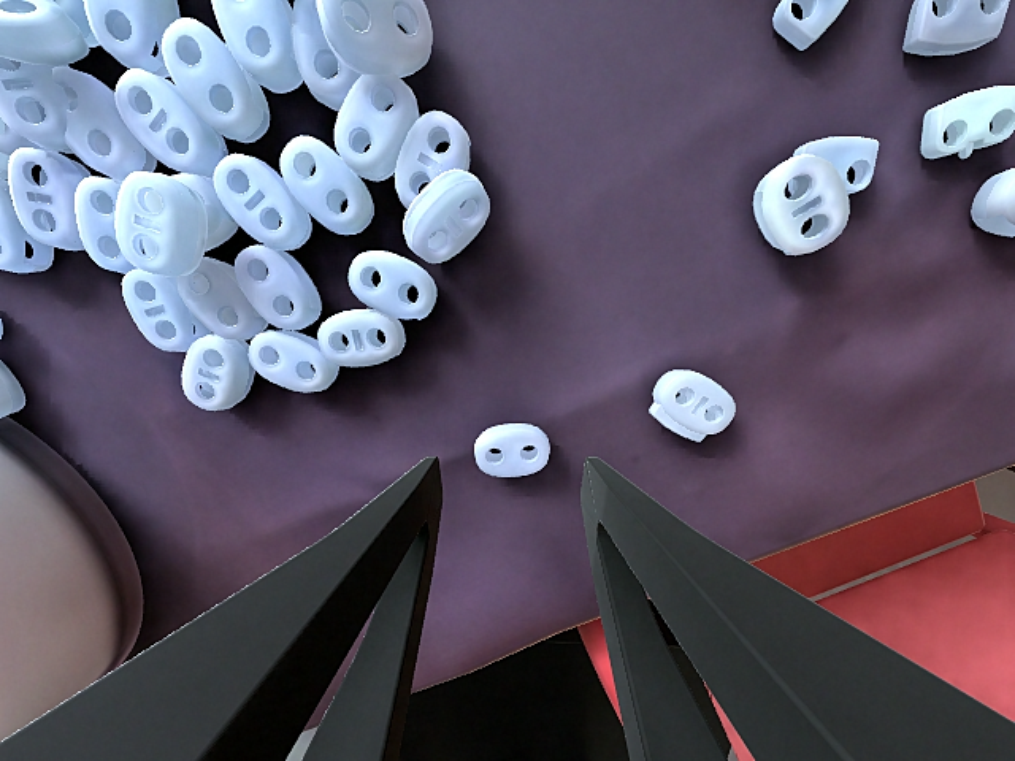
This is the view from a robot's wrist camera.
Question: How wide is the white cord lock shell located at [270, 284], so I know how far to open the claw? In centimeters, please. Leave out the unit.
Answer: 1.6

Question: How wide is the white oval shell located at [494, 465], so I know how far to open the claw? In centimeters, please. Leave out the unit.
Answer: 2.2

